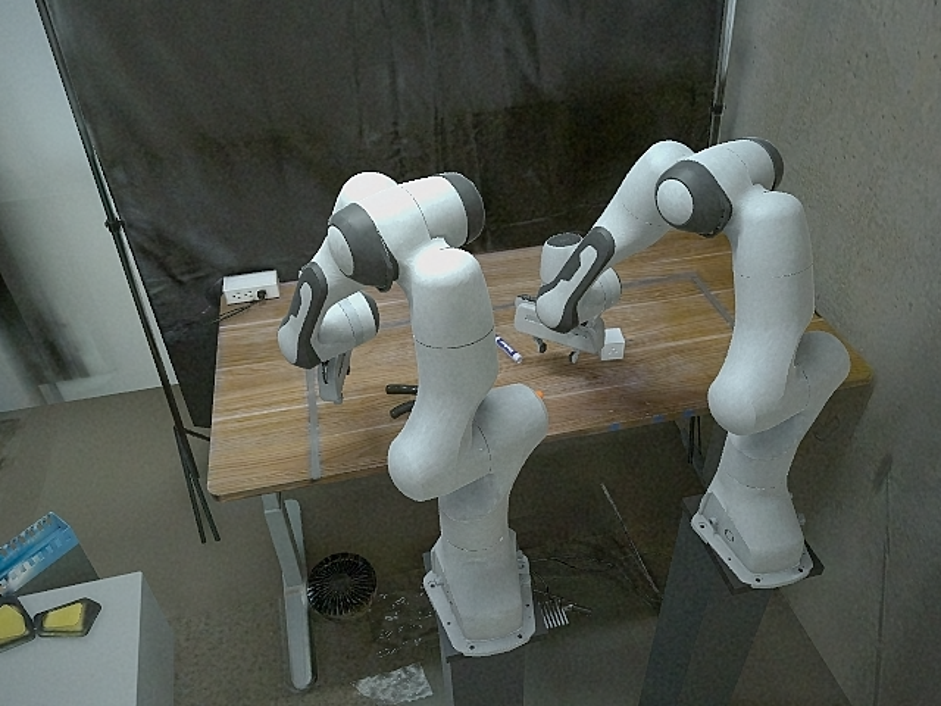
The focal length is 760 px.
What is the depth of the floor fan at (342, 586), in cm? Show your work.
Actual size ≈ 21.3 cm
Edge pixels: (316, 613), (368, 562)
Size in the image = √((368 − 316)² + (613 − 562)²) = 73 px
Depth = focal length × actual size ÷ size in the image = 760 × 21.3 ÷ 73 = 221.8 cm
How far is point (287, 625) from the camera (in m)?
2.206
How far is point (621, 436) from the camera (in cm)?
280.1
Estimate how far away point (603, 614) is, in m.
2.242
